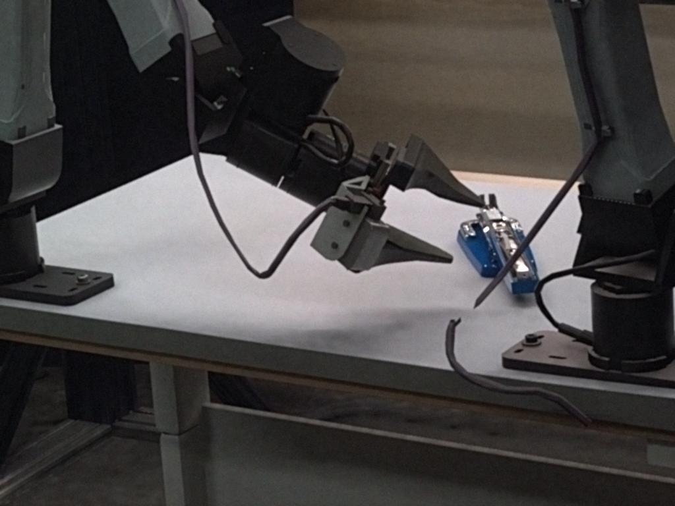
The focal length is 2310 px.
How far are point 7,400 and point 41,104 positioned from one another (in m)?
1.394

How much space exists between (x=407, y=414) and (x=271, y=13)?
667 millimetres

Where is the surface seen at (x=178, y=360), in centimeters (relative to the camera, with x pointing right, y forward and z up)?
(-13.4, 195.6, -9.1)

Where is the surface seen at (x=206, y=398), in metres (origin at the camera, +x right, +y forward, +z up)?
(-0.139, 2.450, -0.155)

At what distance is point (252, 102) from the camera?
6.027 feet

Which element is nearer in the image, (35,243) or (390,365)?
(390,365)

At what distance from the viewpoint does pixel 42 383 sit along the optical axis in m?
3.774

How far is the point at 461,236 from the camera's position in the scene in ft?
6.882

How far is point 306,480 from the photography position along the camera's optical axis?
7.856ft

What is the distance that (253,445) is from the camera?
2.419 meters

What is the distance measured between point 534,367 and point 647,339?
95 mm

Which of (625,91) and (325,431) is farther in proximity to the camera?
(325,431)

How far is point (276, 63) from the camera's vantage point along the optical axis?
1.814 m

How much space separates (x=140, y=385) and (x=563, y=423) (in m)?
2.030

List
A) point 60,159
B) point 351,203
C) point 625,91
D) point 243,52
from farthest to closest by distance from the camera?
1. point 243,52
2. point 60,159
3. point 351,203
4. point 625,91

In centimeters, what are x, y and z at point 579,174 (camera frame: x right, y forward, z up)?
(17.9, 170.7, 5.8)

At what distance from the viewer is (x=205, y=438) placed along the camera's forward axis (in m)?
2.453

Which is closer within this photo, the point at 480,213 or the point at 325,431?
the point at 480,213

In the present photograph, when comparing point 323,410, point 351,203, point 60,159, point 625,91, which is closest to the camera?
point 625,91

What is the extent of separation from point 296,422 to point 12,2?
61.8cm

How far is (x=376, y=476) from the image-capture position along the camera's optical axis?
2343 millimetres

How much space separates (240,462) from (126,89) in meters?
1.188

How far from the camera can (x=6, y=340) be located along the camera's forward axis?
3.790m
